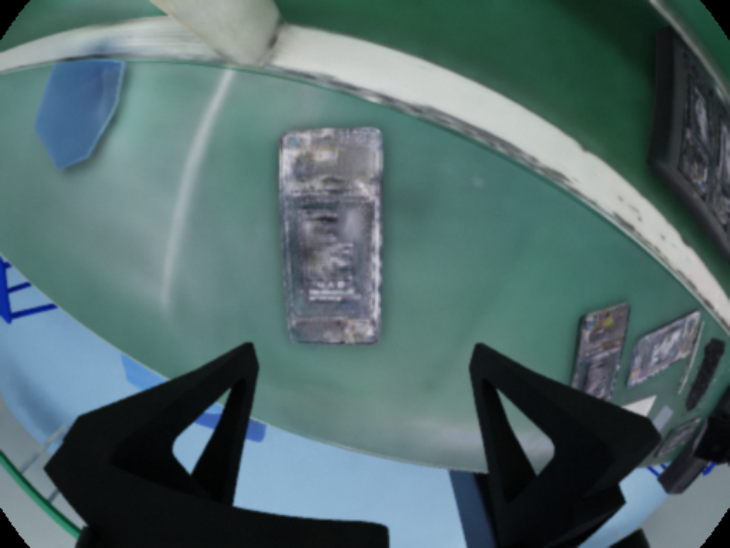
Estimate depth: the disassembled phone at pixel (593,374).
A. 4.4 inches
B. 6.5 inches
C. 9.5 inches

C

Estimate the extra distance from the camera to the flat blue bag at pixel (93,102) compared with the spot at pixel (201,467).
A. 3.6 inches
B. 2.2 inches

A

Quick one: depth of the tray at pixel (667,151)?
A. 2.1 inches
B. 6.7 inches
C. 1.2 inches
D. 3.7 inches

B

Note to self: check how much farther the spot at pixel (620,64) is from the camera than the spot at pixel (533,420).
A. 2.3 inches
B. 15.5 inches
C. 8.2 inches
D. 4.4 inches

D

